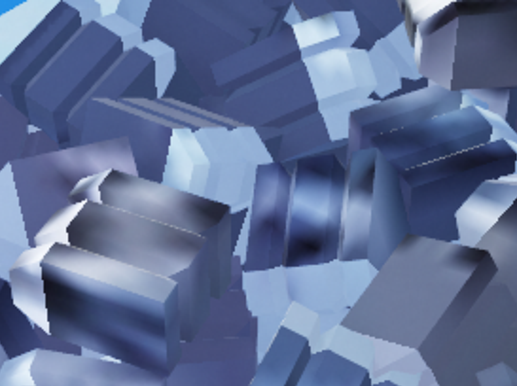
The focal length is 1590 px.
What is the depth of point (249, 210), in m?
0.244
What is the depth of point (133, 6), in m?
0.257
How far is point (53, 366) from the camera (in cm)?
20.1
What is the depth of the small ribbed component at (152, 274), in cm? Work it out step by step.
True size: about 2.5 cm
Edge pixels: (38, 234), (218, 298)
Size in pixels = sqrt((218 - 38)^2 + (298 - 234)^2) = 191 px
Distance from the camera = focal length * true size / size in pixels = 1590 * 2.5 / 191 = 20.8 cm
